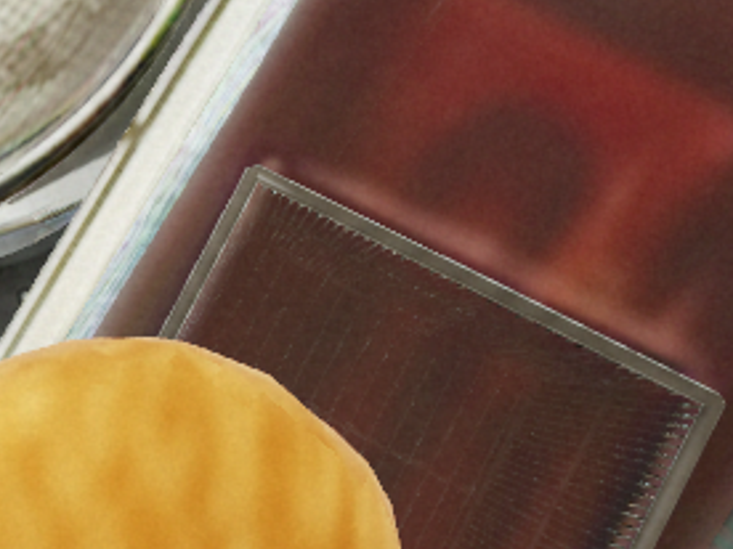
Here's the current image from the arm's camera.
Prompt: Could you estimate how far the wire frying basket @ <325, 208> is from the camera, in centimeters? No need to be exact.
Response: around 17 cm

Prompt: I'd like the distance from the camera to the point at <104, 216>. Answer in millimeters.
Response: around 143 mm

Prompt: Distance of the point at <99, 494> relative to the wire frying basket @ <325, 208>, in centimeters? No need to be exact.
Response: around 11 cm

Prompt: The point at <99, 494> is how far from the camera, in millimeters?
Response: around 70 mm

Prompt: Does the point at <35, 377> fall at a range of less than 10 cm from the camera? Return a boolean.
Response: true

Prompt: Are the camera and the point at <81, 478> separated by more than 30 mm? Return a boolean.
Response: true

